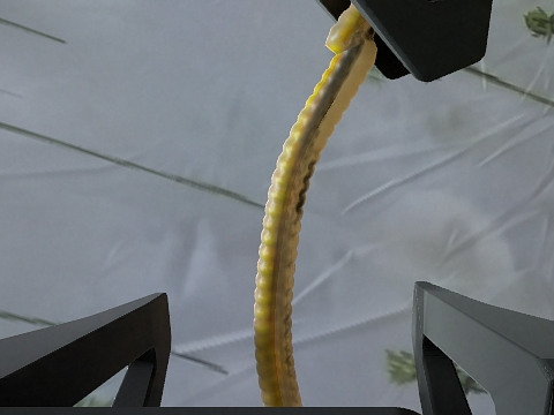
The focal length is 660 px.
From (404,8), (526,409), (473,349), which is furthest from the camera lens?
(404,8)

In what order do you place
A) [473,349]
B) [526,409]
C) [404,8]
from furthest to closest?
[404,8]
[473,349]
[526,409]

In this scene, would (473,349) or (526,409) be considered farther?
(473,349)

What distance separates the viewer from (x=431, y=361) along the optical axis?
0.138 metres

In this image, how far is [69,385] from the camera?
9.9 cm

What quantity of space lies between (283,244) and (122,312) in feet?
0.114

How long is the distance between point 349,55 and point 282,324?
58 mm

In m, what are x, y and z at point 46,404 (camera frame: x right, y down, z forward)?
(-0.031, 0.027, 0.092)

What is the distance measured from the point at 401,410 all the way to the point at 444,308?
1.93 inches

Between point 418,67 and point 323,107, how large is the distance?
0.067ft

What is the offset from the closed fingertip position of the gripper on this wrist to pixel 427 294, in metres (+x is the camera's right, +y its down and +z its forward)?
(0.027, -0.007, -0.023)

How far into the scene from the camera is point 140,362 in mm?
144

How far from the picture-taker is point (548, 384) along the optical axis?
0.073 metres

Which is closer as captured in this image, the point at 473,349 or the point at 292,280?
the point at 473,349

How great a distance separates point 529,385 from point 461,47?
0.244 ft

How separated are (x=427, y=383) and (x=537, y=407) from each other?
5.9cm

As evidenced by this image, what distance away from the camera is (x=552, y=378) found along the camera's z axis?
73 mm

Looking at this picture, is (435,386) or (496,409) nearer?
(496,409)

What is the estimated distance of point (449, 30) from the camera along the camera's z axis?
0.128 m

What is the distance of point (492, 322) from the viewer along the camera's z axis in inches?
3.88

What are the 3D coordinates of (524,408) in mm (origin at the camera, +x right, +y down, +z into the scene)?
(31, 25, 81)

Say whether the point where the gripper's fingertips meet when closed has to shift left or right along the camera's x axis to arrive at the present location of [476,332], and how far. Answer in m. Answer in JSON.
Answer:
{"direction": "right", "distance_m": 0.027}

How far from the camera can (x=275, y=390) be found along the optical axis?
14.1 cm

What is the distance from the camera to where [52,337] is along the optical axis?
4.11 inches

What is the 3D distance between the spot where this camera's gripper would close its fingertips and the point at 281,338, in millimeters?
15

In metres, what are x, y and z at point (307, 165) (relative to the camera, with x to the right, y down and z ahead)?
(0.006, -0.009, 0.137)
